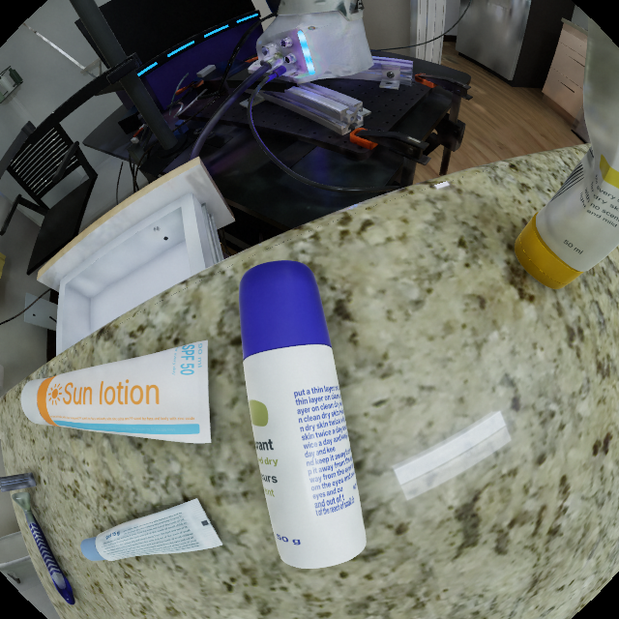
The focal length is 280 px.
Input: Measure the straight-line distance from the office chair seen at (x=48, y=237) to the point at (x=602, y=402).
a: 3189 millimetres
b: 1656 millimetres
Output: b
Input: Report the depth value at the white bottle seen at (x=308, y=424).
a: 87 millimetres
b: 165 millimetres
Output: a
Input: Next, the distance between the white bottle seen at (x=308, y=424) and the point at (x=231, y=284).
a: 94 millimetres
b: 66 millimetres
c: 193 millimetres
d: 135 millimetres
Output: a
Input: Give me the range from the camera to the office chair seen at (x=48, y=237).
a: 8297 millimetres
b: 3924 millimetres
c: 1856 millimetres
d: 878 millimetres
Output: d
